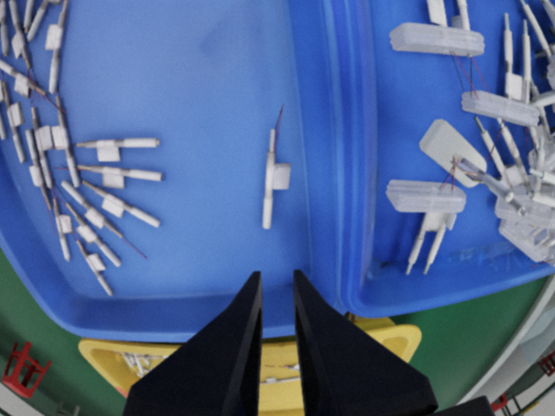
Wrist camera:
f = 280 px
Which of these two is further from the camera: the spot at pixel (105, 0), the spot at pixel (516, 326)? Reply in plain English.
Comparing the spot at pixel (516, 326) and the spot at pixel (105, 0), the more distant object is the spot at pixel (516, 326).
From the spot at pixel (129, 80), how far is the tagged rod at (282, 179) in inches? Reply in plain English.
The real-world distance between the spot at pixel (129, 80) and the tagged rod at (282, 179) is approximately 4.0 inches.
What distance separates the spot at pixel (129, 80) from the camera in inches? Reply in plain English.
The distance between the camera and the spot at pixel (129, 80) comes out to 4.8 inches.
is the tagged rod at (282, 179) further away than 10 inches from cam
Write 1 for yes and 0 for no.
0
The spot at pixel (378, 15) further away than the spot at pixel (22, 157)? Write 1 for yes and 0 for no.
0
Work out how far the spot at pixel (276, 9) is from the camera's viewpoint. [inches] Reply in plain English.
Seen from the camera, the spot at pixel (276, 9) lies at a depth of 4.4 inches.
